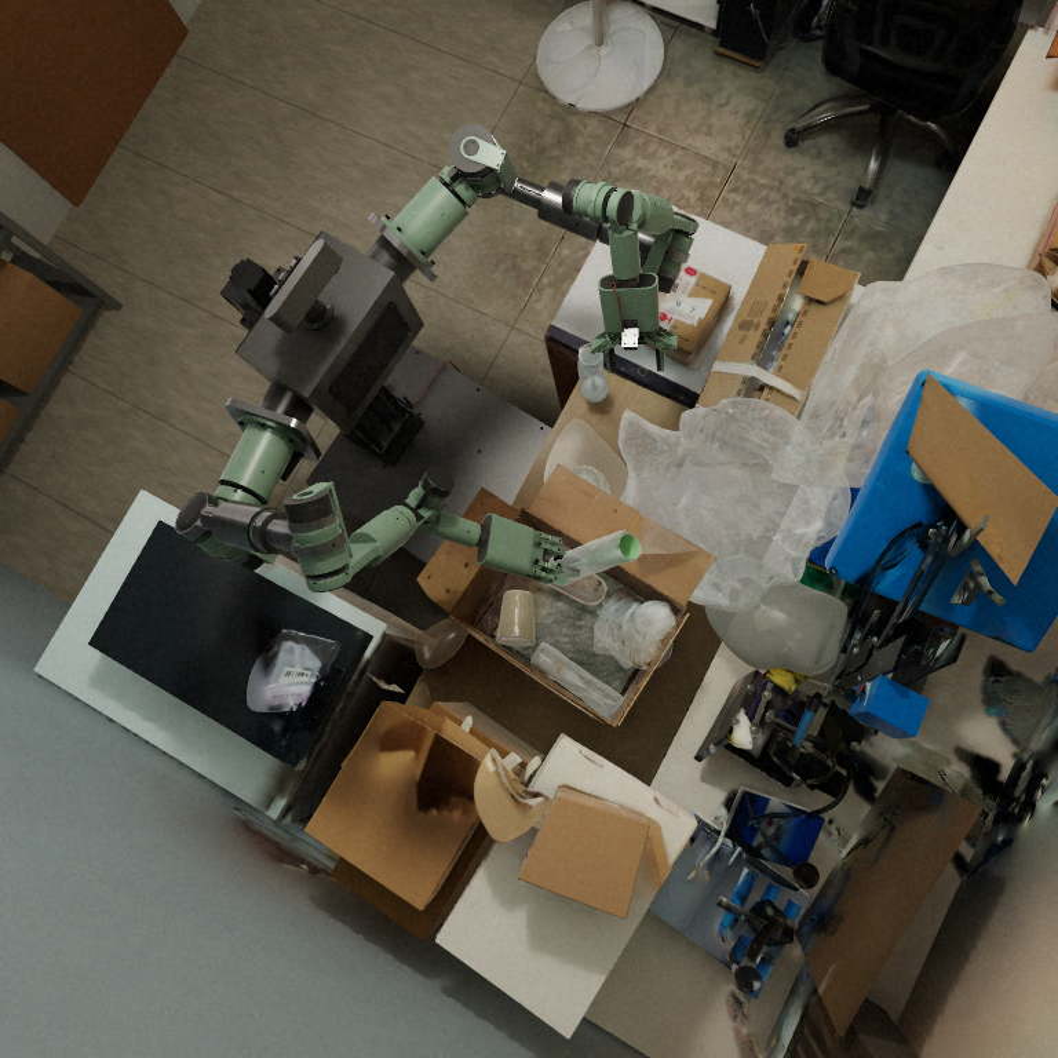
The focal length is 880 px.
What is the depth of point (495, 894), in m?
1.525
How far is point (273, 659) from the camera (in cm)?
189.9
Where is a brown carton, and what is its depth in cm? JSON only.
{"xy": [416, 836], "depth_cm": 152.6}
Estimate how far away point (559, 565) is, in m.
1.676
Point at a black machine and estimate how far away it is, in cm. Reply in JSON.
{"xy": [201, 612], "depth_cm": 195.0}
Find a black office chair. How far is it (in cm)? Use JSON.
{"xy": [934, 50], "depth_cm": 236.4}
